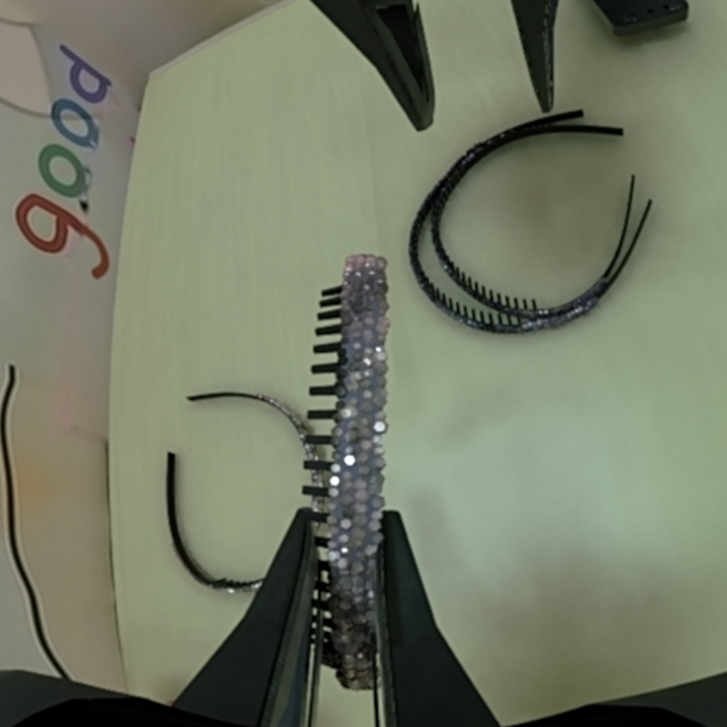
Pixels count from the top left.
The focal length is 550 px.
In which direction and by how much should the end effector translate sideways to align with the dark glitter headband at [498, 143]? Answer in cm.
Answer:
9.3 cm to the right.
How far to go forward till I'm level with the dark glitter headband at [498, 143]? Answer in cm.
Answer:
29.4 cm.
